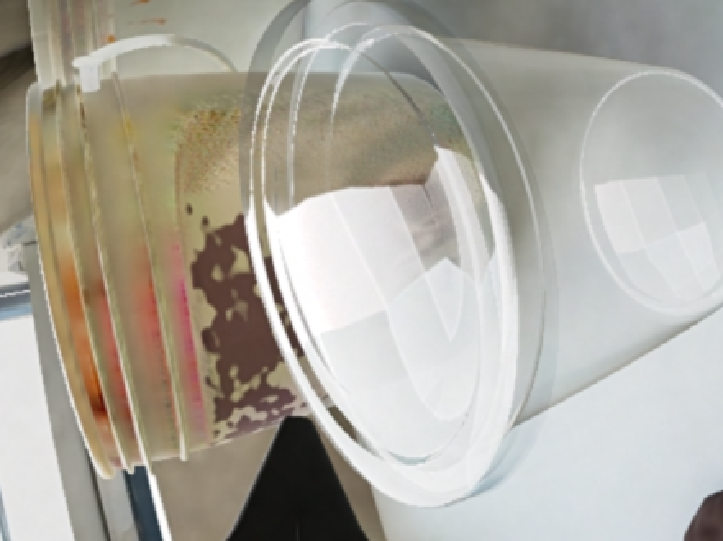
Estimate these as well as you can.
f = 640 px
Measured sideways from the fingers, the position of the clear plastic lid @ (391, 150) is two centimetres right.
The clear plastic lid @ (391, 150) has a depth from the camera of twelve centimetres.
For the fingertips to be even with the spot at pixel (115, 238), the arm must advance twelve centimetres.
